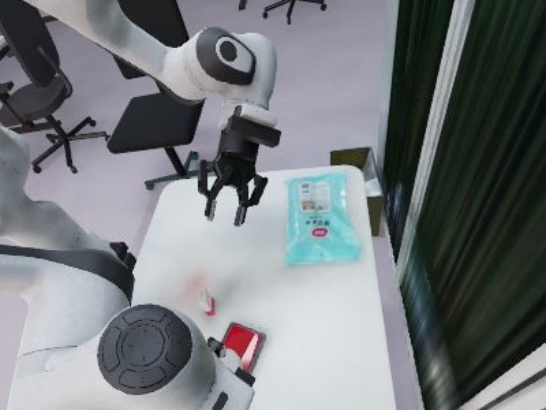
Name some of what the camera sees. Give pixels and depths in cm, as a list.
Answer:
- teal wet wipes pack [324, 207]: 82.8 cm
- black furniture [169, 126]: 153.7 cm

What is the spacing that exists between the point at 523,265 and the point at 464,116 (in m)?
0.296

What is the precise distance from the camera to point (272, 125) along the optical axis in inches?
22.46

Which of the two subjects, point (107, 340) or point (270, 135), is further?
point (270, 135)

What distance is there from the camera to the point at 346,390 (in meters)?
0.580

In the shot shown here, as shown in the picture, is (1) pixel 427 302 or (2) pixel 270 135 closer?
(2) pixel 270 135

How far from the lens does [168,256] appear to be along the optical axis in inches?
32.98

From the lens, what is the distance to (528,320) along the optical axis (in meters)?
0.472

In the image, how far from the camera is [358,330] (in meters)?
0.646

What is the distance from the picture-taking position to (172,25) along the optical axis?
5.067 feet

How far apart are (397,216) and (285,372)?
859mm

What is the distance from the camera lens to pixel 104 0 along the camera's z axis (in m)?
0.450

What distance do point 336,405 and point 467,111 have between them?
0.566m

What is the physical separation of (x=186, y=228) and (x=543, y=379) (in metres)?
0.749

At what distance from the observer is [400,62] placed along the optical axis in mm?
1095

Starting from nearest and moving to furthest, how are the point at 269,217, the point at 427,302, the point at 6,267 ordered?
the point at 6,267 < the point at 269,217 < the point at 427,302

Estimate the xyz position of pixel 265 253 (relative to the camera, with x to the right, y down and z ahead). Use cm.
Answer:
(-2.5, 12.1, 79.6)

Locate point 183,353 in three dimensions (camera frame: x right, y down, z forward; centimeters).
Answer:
(-7.3, 11.9, 25.5)
